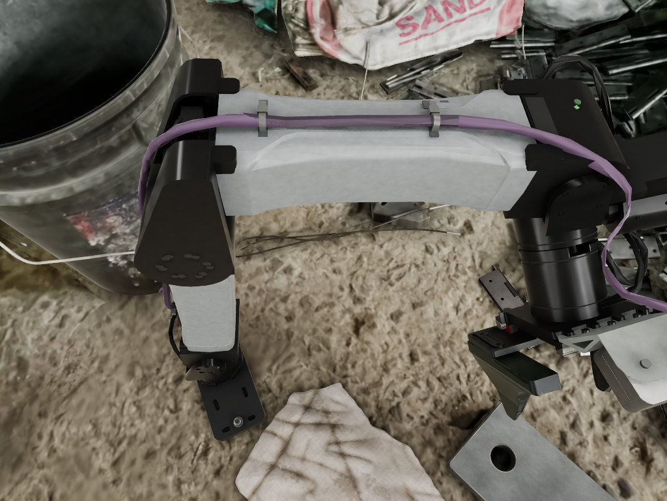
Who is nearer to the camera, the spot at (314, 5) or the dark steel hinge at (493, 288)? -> The dark steel hinge at (493, 288)
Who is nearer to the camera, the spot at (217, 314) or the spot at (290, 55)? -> The spot at (217, 314)
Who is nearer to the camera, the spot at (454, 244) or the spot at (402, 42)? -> The spot at (454, 244)
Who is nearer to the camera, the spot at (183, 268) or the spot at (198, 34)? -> The spot at (183, 268)
